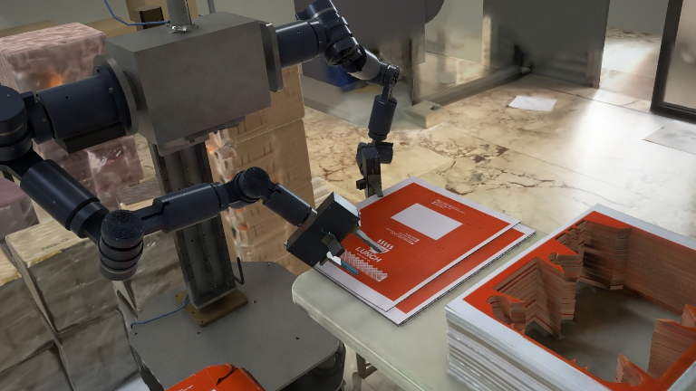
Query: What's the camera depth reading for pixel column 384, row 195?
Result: 1.71m.
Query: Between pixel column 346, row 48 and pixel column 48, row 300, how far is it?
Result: 1.24m.
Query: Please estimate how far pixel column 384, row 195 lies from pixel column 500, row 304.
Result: 0.67m.
